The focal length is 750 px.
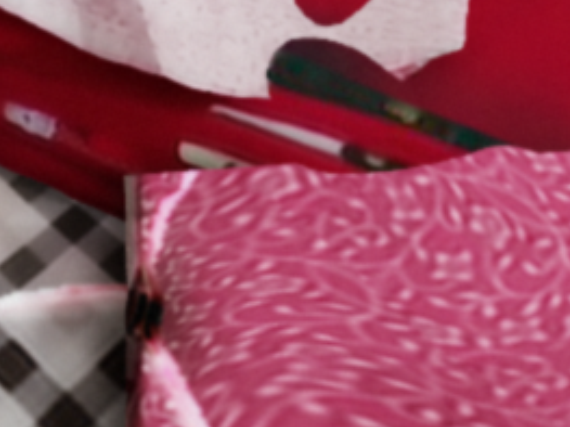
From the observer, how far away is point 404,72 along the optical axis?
215 millimetres

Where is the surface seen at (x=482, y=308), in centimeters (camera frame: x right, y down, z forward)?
(4.4, 2.1, 19.3)

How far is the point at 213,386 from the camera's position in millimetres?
183

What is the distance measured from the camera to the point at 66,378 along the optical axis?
193mm

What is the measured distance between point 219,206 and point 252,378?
4.2cm

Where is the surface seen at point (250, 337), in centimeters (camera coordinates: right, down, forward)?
(-0.9, 2.9, 18.8)

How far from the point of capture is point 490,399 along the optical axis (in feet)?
0.607

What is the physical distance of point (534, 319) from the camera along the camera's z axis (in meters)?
0.192

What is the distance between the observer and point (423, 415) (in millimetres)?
184

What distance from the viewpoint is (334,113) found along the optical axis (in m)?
0.208

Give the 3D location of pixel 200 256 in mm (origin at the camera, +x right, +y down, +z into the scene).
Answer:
(-22, 11, 194)

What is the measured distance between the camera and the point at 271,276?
194 mm

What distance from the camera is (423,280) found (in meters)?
0.195
